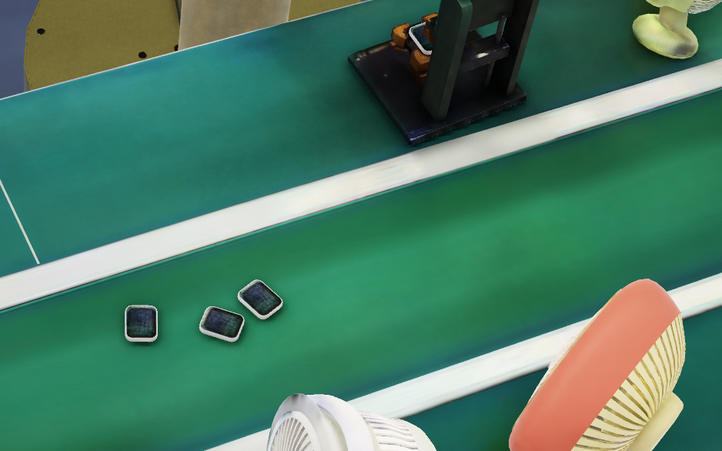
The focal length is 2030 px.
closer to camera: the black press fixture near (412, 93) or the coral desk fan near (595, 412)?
the coral desk fan
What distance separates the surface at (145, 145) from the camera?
253 cm
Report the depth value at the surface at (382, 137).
259 cm
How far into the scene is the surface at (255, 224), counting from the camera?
248 cm
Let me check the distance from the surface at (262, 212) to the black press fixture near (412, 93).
27 cm
